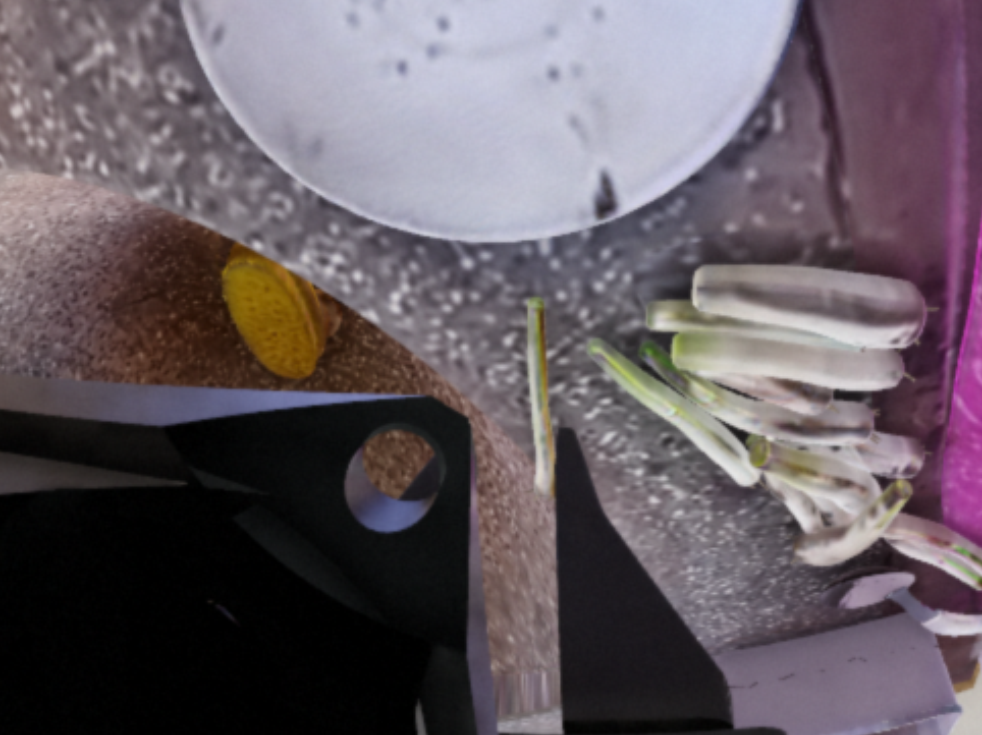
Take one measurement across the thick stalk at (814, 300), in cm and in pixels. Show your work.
Physical size ≈ 1.4 cm
Endpoints: (810, 329), (820, 269)
Size in pixels = √((820 − 810)² + (329 − 269)²) = 61 px
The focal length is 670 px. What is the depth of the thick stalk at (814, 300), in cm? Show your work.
Depth = focal length × physical size / size in pixels = 670 × 1.4 / 61 = 15.4 cm
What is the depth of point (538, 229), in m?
0.128
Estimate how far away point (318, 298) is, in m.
0.463
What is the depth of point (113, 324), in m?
0.413
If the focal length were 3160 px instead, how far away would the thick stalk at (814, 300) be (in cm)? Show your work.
Depth = focal length × physical size / size in pixels = 3160 × 1.4 / 61 = 72.5 cm
